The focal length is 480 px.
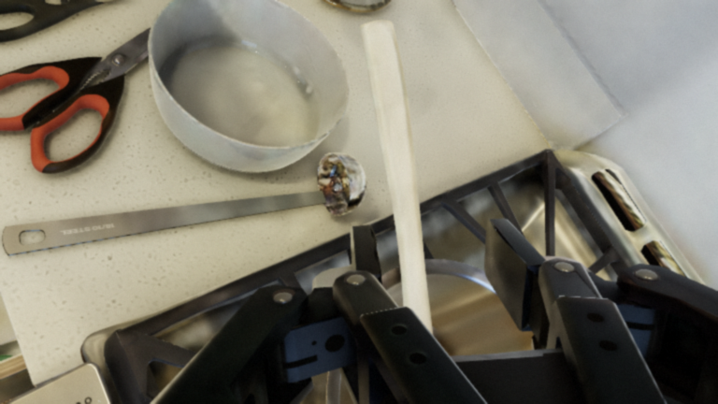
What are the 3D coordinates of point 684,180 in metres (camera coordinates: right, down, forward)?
(0.385, -0.025, 0.568)

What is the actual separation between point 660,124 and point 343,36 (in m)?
0.393

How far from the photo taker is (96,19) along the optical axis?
1.477 ft

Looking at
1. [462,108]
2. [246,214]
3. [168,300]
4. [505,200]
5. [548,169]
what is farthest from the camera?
[462,108]

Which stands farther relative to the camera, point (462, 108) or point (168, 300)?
point (462, 108)

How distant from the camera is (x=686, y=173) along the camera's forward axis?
1.852 ft

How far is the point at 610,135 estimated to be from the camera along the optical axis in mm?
619

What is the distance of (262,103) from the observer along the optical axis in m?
0.482

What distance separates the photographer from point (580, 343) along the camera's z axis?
0.290 feet

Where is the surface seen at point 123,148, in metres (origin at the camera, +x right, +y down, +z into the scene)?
(-0.199, -0.045, 0.406)

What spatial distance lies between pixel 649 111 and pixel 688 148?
60 mm

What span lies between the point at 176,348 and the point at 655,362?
11.04 inches

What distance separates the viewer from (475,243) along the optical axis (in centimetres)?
55.5

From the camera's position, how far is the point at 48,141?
15.04 inches

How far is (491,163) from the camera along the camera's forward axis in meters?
0.602

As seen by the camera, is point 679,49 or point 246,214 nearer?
point 246,214

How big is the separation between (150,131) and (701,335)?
0.418 m
